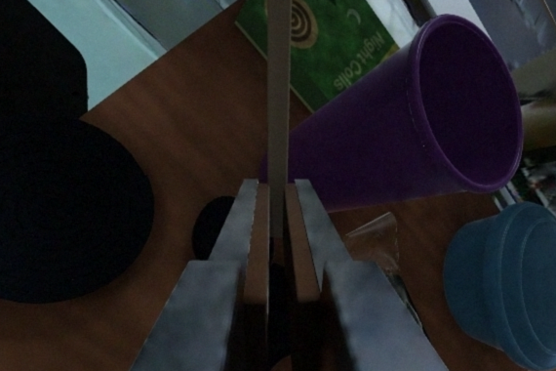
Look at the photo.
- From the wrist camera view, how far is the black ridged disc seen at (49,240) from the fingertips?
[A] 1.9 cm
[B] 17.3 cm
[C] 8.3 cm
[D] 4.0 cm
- B
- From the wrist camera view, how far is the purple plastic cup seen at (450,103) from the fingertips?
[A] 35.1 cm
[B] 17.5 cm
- B
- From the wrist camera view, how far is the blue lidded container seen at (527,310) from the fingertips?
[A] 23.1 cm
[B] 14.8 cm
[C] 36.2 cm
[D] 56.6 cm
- C
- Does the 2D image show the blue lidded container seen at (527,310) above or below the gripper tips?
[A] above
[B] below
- B
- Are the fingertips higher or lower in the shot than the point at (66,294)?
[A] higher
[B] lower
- A
